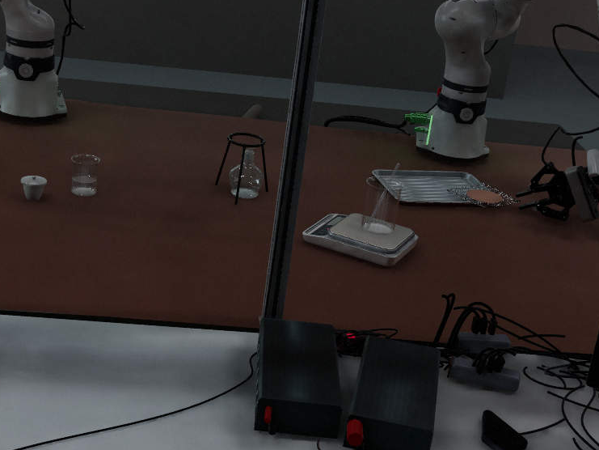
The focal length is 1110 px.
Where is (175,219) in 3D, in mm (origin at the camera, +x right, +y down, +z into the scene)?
(-249, -10, 2228)

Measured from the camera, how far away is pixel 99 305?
6.066 feet

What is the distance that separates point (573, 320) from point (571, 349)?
12.0cm

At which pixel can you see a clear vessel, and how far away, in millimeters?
(375, 201), 2161 millimeters

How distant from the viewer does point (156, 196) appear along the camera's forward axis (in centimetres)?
233.2

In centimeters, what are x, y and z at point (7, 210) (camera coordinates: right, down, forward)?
(-57.0, -2.9, 216.5)

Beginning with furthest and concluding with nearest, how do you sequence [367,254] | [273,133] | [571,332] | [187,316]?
[273,133] → [367,254] → [571,332] → [187,316]

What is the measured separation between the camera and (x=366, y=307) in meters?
1.974

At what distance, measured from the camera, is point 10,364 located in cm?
164.6

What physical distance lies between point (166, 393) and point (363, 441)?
0.987ft

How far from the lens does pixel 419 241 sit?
228.7 centimetres

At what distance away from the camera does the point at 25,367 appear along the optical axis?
64.70 inches

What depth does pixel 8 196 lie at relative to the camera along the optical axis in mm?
2229

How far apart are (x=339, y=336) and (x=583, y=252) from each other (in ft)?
2.478

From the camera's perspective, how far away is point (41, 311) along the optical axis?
180.5 cm

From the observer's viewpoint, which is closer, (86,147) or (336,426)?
(336,426)

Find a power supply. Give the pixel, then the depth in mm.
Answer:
(288,387), 1584 mm

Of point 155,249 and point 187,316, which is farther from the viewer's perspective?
point 155,249

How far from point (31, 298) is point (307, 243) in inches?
23.32

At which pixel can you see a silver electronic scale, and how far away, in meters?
[352, 244], 2.160 meters
